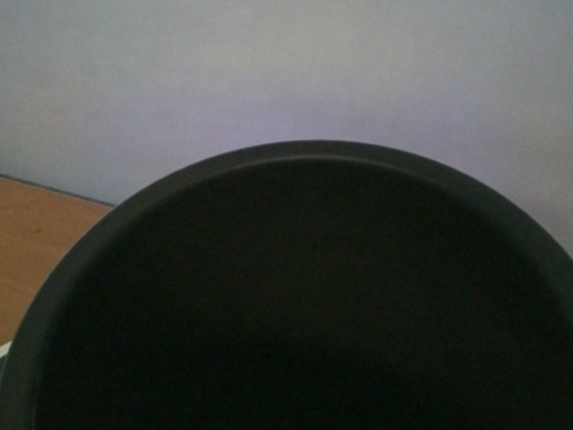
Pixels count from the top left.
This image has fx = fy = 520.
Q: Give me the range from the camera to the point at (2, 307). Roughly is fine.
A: Approximately 36 centimeters
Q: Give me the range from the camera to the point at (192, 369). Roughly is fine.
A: Approximately 12 centimeters
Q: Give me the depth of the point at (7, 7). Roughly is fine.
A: Approximately 35 centimeters
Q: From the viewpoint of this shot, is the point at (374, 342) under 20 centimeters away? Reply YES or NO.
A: YES
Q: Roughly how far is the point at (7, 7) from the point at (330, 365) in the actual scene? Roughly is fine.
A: Approximately 35 centimeters
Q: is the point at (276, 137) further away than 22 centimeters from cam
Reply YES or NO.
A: YES
